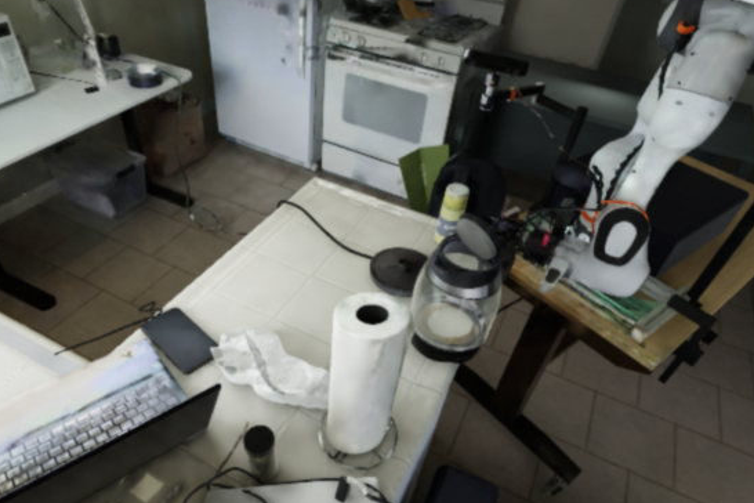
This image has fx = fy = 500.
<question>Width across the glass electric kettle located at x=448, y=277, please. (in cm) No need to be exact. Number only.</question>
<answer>15</answer>
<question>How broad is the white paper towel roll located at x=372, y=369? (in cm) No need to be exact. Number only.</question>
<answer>10</answer>
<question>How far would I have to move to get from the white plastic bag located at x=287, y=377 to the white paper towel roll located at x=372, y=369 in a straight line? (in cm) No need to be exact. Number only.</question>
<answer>24</answer>
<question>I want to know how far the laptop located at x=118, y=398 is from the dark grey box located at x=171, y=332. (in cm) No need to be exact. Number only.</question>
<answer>16</answer>
